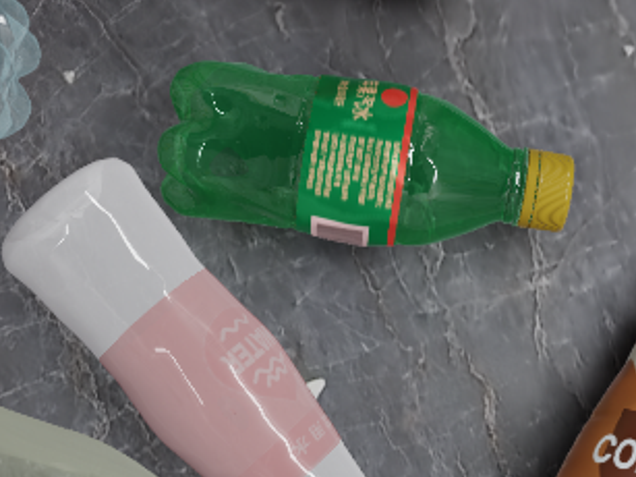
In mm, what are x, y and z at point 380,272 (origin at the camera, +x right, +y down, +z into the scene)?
(25, 14, 556)

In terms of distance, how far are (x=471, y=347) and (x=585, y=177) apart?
0.280 feet

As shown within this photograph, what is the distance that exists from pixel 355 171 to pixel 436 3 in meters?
0.115

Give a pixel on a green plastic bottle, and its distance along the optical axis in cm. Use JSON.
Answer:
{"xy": [305, 173], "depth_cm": 50.6}

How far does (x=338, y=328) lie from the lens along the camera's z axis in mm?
551

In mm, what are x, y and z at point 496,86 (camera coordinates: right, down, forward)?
(74, -63, 574)

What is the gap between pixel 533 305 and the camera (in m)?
0.553

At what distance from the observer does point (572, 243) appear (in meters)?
0.558

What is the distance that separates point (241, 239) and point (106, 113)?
7.7 centimetres

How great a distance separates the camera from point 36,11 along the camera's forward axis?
583 mm

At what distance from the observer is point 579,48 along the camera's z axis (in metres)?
0.577

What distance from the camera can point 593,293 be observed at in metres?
0.554

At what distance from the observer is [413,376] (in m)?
0.547

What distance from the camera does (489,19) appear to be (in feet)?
1.905
